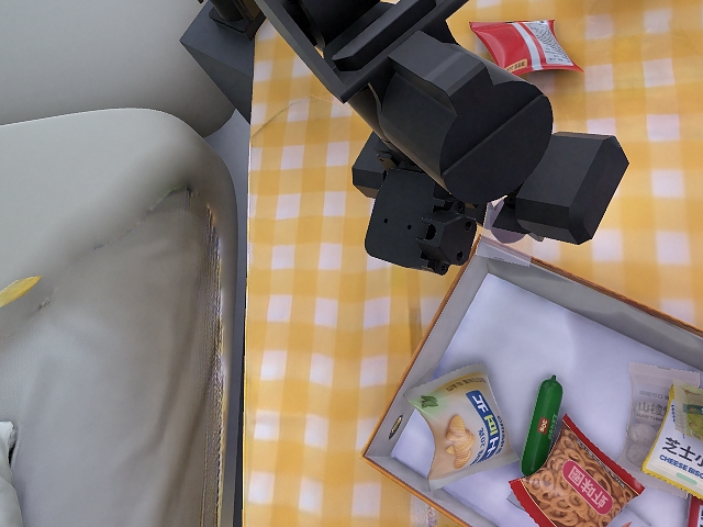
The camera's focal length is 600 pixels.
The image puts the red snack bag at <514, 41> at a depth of 62 centimetres.
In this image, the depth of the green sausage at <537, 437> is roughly 52 centimetres.
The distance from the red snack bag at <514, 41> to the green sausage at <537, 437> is 39 centimetres.
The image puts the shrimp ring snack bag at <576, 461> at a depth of 48 centimetres.
